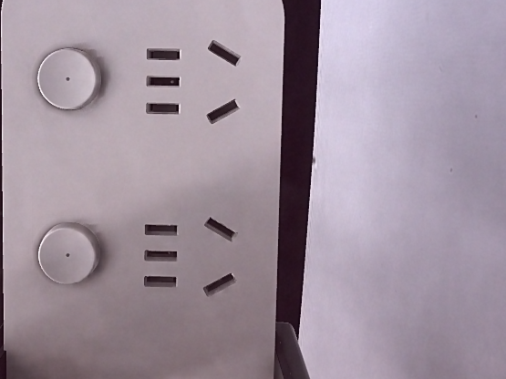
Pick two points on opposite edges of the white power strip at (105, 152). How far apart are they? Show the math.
Physical size ≈ 6.6 cm
Edge pixels: (2, 152), (280, 152)
Size in pixels = 280 - 2 = 278 px
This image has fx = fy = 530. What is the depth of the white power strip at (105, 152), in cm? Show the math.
Distance = focal length × physical size / size in pixels = 530 × 6.6 / 278 = 12.6 cm
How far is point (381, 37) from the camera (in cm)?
26.4
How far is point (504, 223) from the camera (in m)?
0.182
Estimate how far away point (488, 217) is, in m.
0.190
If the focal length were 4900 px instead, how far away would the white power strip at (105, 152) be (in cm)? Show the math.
Distance = focal length × physical size / size in pixels = 4900 × 6.6 / 278 = 116.3 cm
